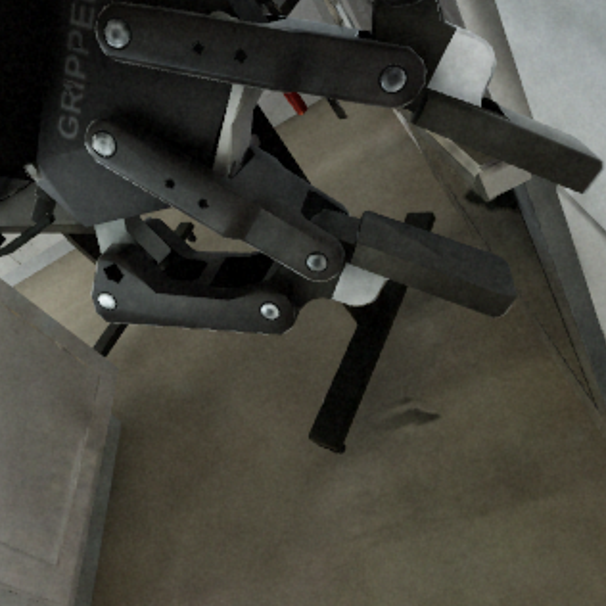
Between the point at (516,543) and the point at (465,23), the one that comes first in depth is the point at (465,23).
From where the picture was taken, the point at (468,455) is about 100 cm away.
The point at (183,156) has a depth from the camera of 11 cm.
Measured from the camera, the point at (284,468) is 117 cm away.
